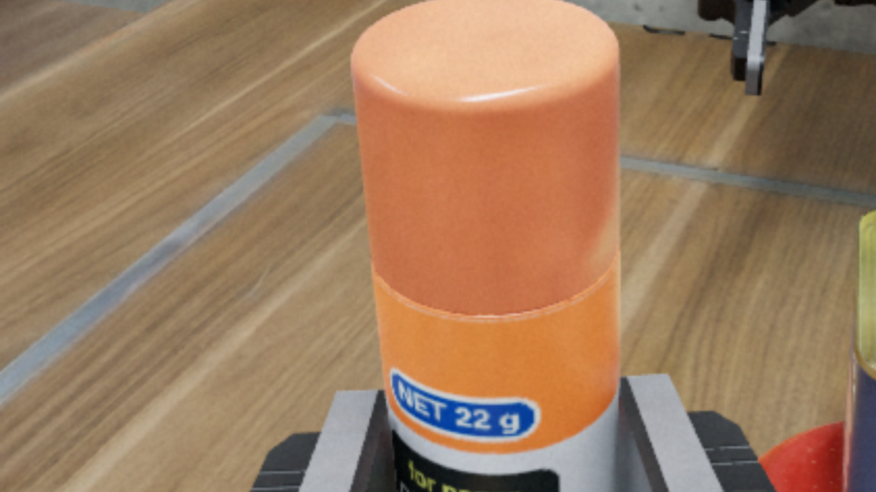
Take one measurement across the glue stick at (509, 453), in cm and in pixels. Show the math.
Real size: about 2.6 cm
Edge pixels: (392, 453), (618, 453)
Size in pixels = 618 - 392 = 226 px
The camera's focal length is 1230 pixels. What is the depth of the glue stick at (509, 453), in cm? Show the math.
Depth = focal length * real size / size in pixels = 1230 * 2.6 / 226 = 14.2 cm
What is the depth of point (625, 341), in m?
0.61
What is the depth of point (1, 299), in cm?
65.2
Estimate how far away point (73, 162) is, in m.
0.79
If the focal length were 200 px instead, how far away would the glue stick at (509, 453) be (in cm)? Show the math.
Depth = focal length * real size / size in pixels = 200 * 2.6 / 226 = 2.3 cm
